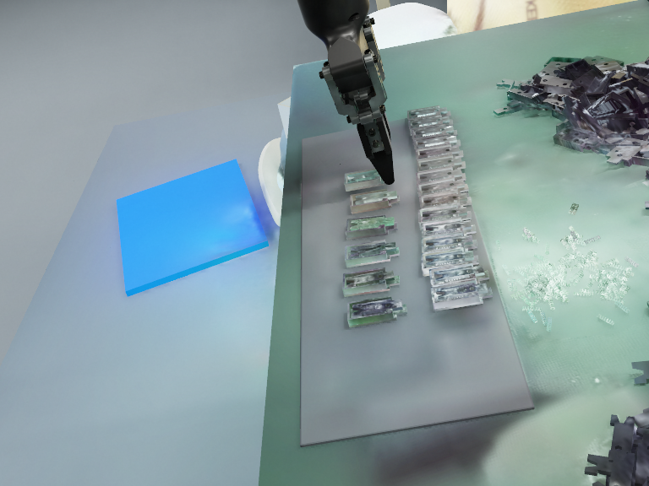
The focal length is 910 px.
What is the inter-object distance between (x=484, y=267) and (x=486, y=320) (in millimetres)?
55

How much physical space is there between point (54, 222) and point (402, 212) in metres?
1.829

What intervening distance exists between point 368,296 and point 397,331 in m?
0.045

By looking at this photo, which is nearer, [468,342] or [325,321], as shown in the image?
[468,342]

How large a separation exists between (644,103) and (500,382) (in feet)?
1.033

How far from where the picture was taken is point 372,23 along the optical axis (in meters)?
0.695

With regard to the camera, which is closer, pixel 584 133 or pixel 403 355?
pixel 403 355

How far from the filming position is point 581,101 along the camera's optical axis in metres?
0.726

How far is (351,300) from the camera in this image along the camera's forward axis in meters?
0.604

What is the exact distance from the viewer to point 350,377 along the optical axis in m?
0.541

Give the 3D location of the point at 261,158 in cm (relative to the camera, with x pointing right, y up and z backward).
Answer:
(-15.0, 20.2, -215.8)

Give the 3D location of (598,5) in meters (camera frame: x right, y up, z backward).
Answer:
(0.531, 0.460, -1.761)

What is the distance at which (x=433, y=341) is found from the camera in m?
0.553

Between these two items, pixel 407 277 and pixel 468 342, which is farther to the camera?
pixel 407 277

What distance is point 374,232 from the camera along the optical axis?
660mm

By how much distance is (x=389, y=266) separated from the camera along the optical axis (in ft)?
2.063

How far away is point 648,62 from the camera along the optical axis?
0.763 metres
